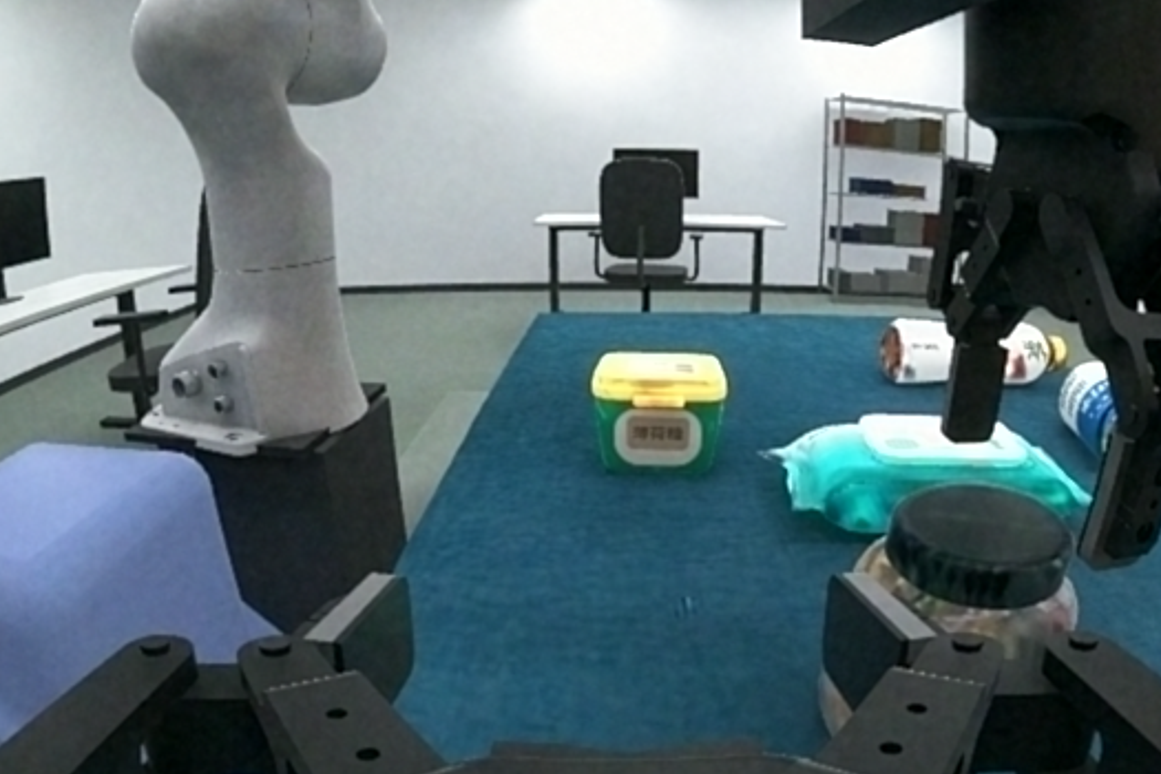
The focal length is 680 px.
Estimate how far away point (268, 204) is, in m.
0.47
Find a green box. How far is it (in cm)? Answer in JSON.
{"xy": [668, 394], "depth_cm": 44.1}
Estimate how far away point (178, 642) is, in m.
0.08
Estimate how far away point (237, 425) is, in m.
0.51
